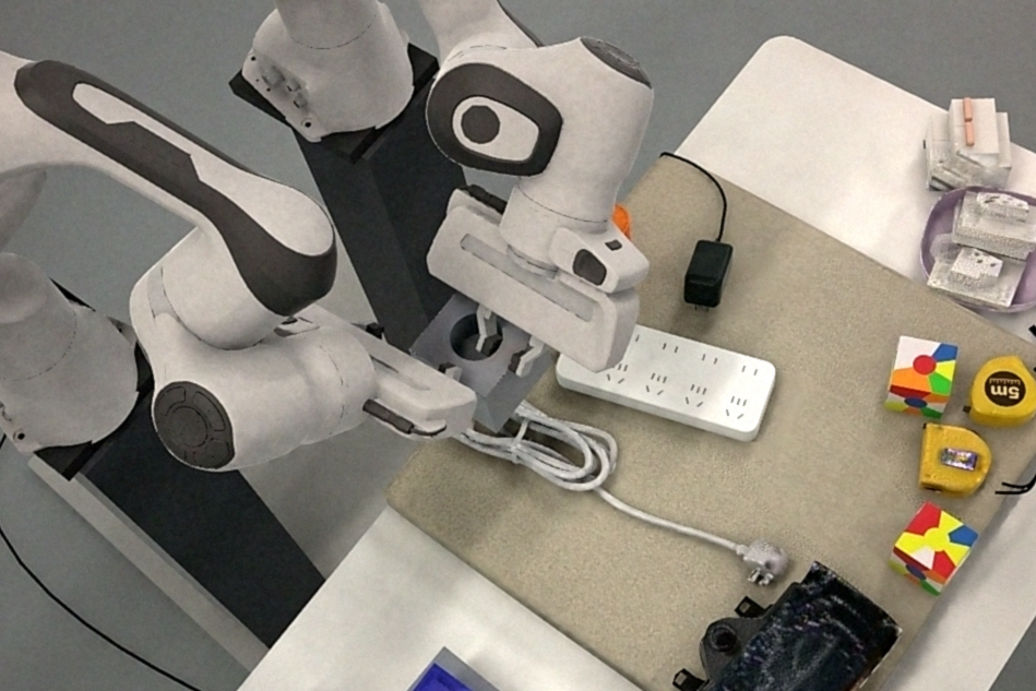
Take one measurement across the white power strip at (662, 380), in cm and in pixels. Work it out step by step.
Actual size ≈ 8.6 cm
Opposite edges: (653, 414), (676, 336)
Size in the image = √((676 - 653)² + (414 - 336)²) = 81 px
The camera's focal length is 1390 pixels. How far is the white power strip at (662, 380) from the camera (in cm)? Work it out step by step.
Depth = focal length · actual size / size in the image = 1390 · 8.6 / 81 = 147.6 cm
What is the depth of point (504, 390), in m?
1.27
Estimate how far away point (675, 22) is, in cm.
266.1
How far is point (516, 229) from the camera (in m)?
1.17
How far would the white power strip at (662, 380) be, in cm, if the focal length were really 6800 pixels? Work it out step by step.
Depth = focal length · actual size / size in the image = 6800 · 8.6 / 81 = 722.0 cm
